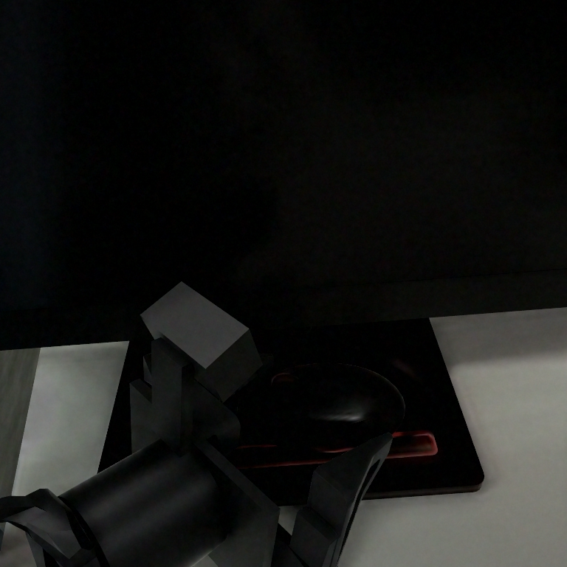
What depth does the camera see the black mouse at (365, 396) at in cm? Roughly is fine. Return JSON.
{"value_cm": 33}
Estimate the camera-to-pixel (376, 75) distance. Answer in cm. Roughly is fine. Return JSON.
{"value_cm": 22}
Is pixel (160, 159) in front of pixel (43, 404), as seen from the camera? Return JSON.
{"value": true}
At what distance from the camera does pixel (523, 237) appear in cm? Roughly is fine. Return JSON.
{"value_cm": 25}
